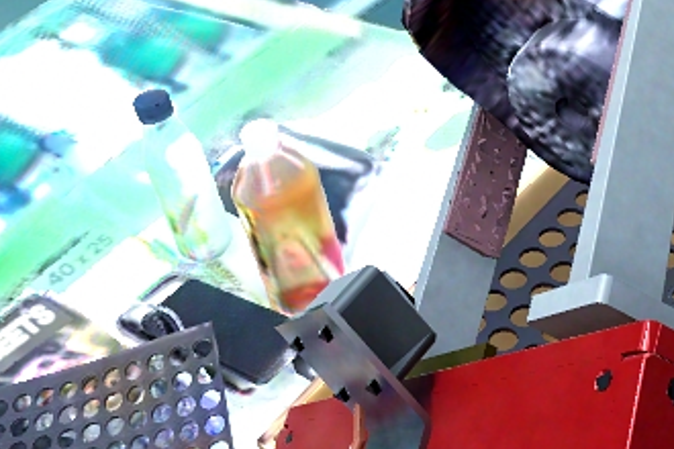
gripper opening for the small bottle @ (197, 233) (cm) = 5.0
